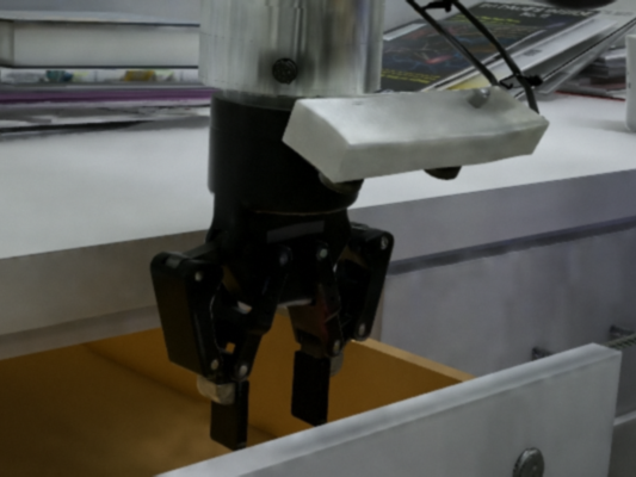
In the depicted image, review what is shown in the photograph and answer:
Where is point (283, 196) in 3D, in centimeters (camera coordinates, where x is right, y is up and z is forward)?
(-1.6, 2.0, 56.9)

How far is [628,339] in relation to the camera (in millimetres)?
950

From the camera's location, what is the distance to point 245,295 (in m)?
0.595

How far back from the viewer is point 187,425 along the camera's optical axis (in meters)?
0.812

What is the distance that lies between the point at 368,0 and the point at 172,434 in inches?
13.93

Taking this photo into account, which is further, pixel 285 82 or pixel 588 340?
pixel 588 340

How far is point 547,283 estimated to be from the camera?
2.987 ft

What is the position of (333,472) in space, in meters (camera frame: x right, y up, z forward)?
(0.006, -0.098, 0.512)

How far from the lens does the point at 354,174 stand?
1.642 feet

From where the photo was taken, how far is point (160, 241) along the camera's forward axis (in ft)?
2.143

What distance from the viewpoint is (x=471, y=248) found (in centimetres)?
87.0

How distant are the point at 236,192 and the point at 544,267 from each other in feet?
1.278

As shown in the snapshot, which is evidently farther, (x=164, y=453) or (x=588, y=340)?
(x=588, y=340)

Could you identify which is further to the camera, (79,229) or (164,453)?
(164,453)

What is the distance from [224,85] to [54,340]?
17.5 centimetres

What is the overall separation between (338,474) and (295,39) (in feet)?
0.622

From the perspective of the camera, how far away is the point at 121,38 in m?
1.054
